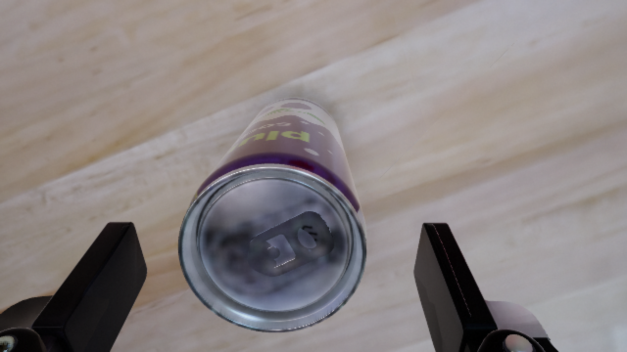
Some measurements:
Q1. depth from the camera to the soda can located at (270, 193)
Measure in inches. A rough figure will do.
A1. 4 inches

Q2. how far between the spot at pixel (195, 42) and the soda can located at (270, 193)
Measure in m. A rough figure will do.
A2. 0.15 metres

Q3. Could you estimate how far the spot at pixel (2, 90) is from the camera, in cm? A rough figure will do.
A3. 22 centimetres

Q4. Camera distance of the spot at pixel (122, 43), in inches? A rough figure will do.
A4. 8 inches

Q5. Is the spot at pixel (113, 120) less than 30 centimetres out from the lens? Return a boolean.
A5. true

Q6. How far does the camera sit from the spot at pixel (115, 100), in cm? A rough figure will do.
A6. 23 centimetres

